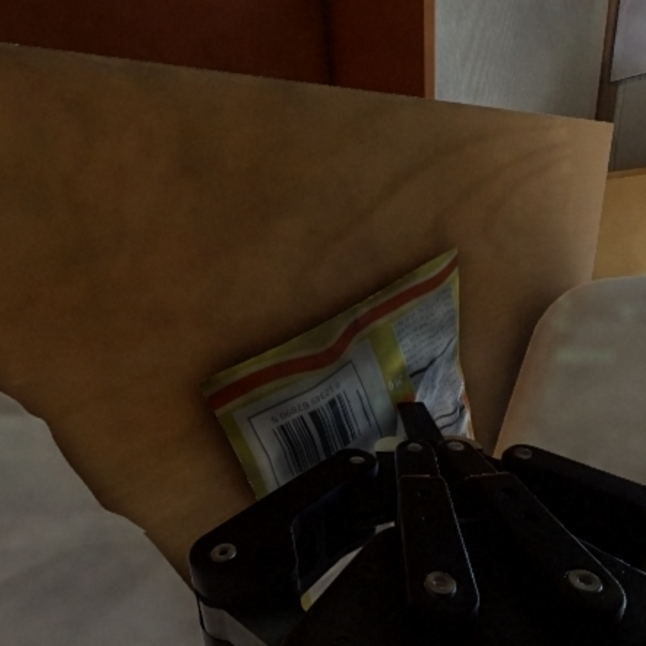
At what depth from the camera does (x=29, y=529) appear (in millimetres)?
101

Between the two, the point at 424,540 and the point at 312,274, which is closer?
the point at 424,540

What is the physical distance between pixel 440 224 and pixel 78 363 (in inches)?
5.77

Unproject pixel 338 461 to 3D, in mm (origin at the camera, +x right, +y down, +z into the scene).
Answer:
(5, 42, 114)

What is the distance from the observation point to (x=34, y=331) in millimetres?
101

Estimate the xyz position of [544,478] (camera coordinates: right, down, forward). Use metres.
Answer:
(0.062, 0.044, 0.105)

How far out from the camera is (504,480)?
0.308ft

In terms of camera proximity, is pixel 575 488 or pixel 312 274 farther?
pixel 312 274

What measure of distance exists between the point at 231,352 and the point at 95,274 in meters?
0.042

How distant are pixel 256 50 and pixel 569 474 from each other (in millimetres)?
373

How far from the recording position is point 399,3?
335 millimetres

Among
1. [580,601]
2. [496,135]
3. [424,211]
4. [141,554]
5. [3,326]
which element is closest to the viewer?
[580,601]

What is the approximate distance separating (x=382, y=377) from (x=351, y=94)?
96 mm

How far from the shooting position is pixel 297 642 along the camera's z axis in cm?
6.1

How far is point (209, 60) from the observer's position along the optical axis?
13.42 inches

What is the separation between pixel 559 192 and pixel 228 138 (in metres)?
0.201

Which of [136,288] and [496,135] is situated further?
[496,135]

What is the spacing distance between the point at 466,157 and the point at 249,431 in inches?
5.84

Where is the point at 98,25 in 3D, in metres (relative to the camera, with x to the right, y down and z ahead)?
(-0.136, -0.176, 0.299)

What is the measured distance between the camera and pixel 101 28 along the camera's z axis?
0.300 metres

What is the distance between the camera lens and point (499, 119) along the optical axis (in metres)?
0.200

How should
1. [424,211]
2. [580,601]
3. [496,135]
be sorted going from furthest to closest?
[496,135]
[424,211]
[580,601]

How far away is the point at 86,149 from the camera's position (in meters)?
0.106
